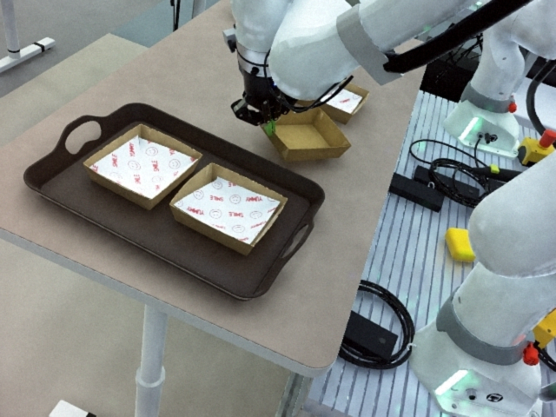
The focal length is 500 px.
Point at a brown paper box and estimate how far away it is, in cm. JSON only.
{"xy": [205, 228], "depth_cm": 73.6}
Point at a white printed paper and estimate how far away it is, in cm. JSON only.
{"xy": [138, 163], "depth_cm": 83.1}
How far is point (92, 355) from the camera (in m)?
1.53
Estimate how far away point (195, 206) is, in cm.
77.5
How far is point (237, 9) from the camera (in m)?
0.65
